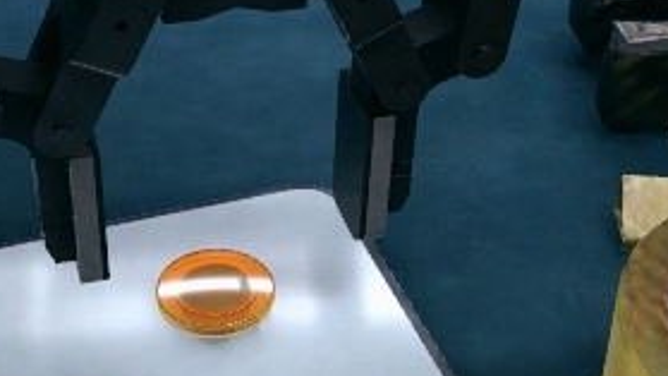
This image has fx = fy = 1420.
700 millimetres — is the spot at <647, 245> closer than that to the camera? Yes or no? Answer: yes
How far do you reckon the spot at <389, 20> is from the orange magnet @ <195, 305>? Answer: 91 millimetres
Which would the camera see as farther away: the orange magnet @ <195, 305> or the spot at <647, 276>? Answer: the orange magnet @ <195, 305>
